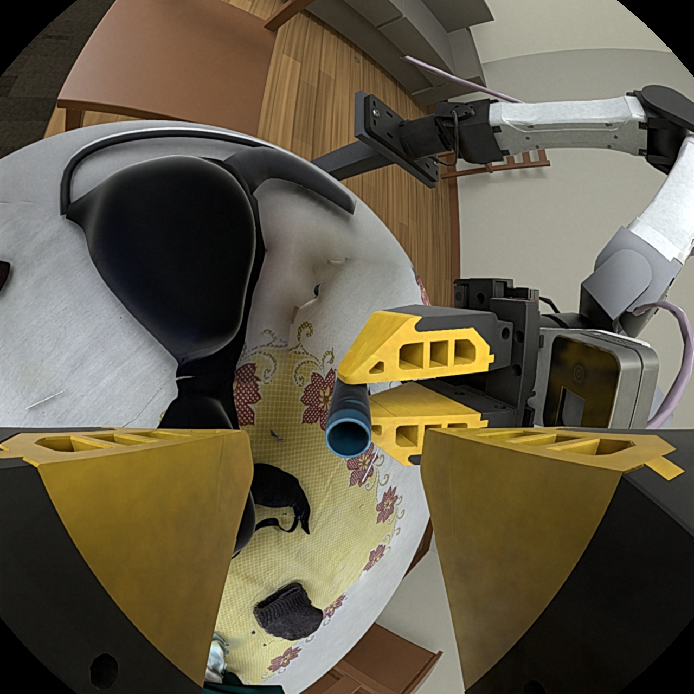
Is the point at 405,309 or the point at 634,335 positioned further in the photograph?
the point at 634,335

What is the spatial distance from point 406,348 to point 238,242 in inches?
4.24

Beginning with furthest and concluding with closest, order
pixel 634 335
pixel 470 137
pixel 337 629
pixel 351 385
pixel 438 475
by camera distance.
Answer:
pixel 337 629 → pixel 470 137 → pixel 634 335 → pixel 351 385 → pixel 438 475

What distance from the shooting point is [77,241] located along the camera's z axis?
0.133 metres

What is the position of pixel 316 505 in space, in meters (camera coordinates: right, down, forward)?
(-0.037, 0.189, 0.326)

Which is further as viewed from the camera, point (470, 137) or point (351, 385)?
point (470, 137)

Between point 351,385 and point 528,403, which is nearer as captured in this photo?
point 351,385

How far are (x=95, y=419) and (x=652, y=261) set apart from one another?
405 millimetres

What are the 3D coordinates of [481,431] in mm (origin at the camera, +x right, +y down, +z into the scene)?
(30, 18, 60)

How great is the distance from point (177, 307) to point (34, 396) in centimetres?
12.6

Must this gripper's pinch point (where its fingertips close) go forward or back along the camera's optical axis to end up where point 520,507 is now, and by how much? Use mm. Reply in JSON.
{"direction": "back", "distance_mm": 46}

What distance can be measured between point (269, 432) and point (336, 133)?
59.92 inches

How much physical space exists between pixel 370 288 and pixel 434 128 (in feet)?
0.801

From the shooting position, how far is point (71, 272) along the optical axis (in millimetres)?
134

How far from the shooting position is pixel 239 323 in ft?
0.535

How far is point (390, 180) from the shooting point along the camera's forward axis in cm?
163.1

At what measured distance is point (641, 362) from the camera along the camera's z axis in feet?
0.207

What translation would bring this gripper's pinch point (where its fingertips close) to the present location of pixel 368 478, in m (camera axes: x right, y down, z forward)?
(0.034, 0.158, 0.326)

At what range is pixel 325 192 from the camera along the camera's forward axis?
0.273 metres

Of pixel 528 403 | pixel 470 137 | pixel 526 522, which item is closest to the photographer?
pixel 526 522

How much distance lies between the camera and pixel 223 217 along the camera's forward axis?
0.481ft

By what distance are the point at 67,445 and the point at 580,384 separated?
135 mm

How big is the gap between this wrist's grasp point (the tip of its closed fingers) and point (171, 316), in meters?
0.117

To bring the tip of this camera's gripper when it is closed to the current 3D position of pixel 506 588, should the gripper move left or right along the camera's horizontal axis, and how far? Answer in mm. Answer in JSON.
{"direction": "right", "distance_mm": 25}

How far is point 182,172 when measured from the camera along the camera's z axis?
0.422ft

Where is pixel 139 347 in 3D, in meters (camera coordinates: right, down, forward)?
(-0.144, 0.001, 0.177)

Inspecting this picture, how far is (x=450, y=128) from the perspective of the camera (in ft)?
0.965
